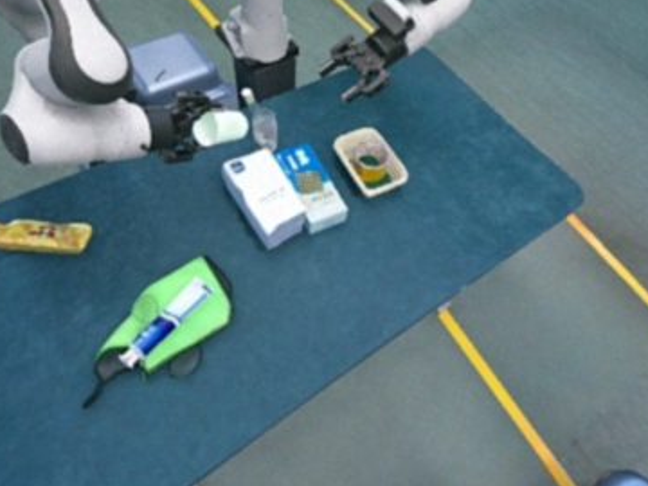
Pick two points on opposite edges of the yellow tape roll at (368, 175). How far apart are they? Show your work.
Actual span ≈ 9.0 cm
Edge pixels: (353, 155), (386, 166)
Span in the image = √((386 - 353)² + (166 - 155)²) = 35 px
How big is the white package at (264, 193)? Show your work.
Actual span ≈ 20.8 cm
Edge pixels: (241, 158), (292, 235)
Span in the image = √((292 - 241)² + (235 - 158)²) = 92 px
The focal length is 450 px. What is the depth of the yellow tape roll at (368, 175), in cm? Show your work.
Depth = focal length × actual span / span in the image = 450 × 9.0 / 35 = 115.7 cm
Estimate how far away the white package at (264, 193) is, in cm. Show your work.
Depth = focal length × actual span / span in the image = 450 × 20.8 / 92 = 101.7 cm
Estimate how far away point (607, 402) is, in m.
1.656
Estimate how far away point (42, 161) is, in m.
0.610
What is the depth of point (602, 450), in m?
1.562
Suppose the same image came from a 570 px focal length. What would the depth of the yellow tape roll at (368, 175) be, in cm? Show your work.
Depth = focal length × actual span / span in the image = 570 × 9.0 / 35 = 146.6 cm
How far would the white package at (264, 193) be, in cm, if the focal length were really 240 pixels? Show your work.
Depth = focal length × actual span / span in the image = 240 × 20.8 / 92 = 54.3 cm
